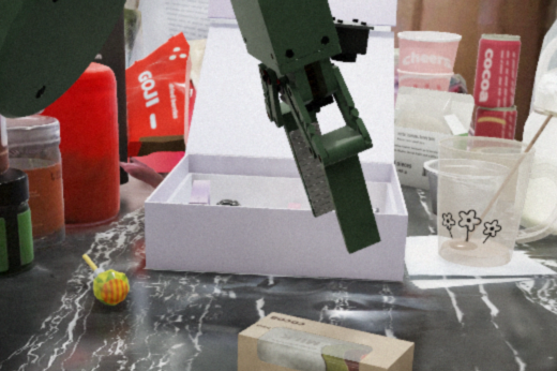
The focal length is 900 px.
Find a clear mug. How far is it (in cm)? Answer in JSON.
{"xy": [484, 214], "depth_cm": 79.2}
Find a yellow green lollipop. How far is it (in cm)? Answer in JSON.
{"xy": [115, 287], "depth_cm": 68.0}
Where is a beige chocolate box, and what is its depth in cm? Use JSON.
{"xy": [287, 347], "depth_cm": 55.0}
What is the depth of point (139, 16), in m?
1.212
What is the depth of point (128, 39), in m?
1.209
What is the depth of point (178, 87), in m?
1.046
